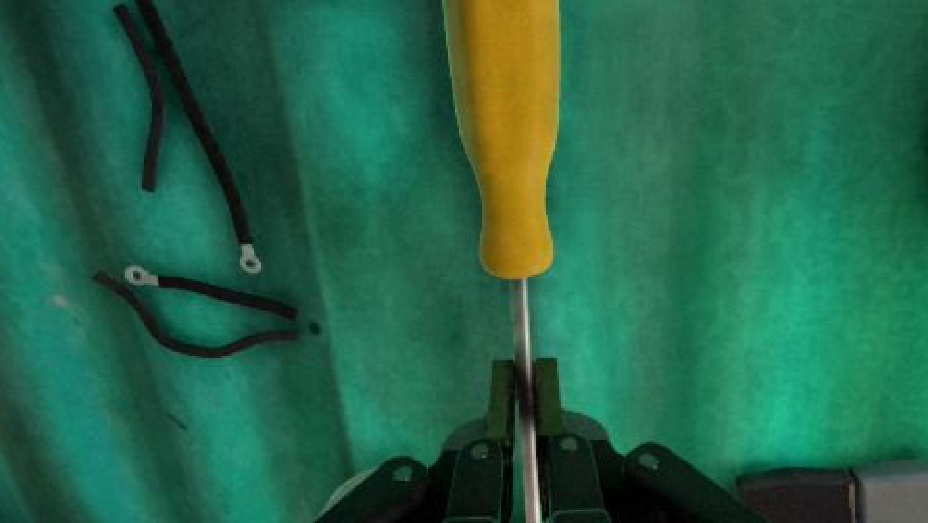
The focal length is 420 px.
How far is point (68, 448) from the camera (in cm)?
24.1
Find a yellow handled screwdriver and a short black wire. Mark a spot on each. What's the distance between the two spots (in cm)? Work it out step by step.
Yellow handled screwdriver: at (517, 54), depth ~ 10.3 cm
Short black wire: at (200, 289), depth ~ 19.2 cm
Offset in the image plane ~ 16.0 cm
Depth offset = 19.2 - 10.3 = 8.9 cm
Distance = sqrt(offset in the image plane**2 + depth offset**2) = sqrt(16.0**2 + 8.9**2) = 18.3 cm
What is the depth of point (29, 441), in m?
0.238
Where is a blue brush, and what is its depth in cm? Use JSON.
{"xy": [925, 508], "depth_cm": 17.7}
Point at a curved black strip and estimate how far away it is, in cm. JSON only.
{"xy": [150, 325], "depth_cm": 20.1}
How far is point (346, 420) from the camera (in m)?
0.209
